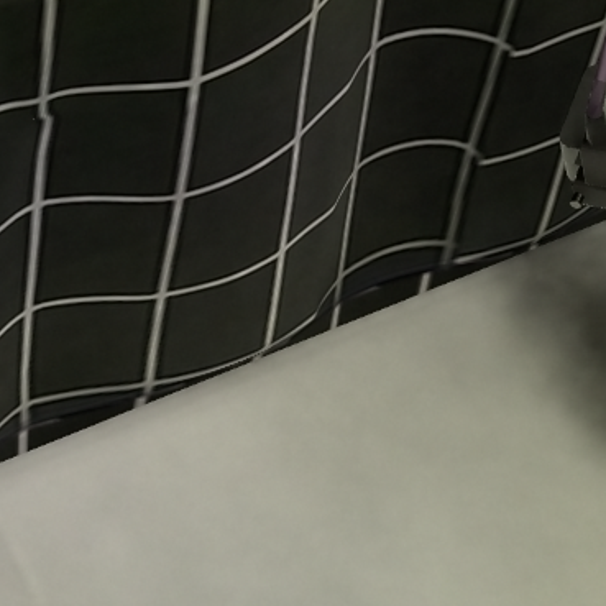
Please tell me the depth of point (161, 577) as seen from the camera.
Options: 2.50m | 1.37m
=> 1.37m
Is the separation between point (421, 253) and the camera under 0.7m?
Options: No | Yes
=> No
What's the depth to point (373, 411)?
Options: 1.41m | 2.50m
=> 1.41m
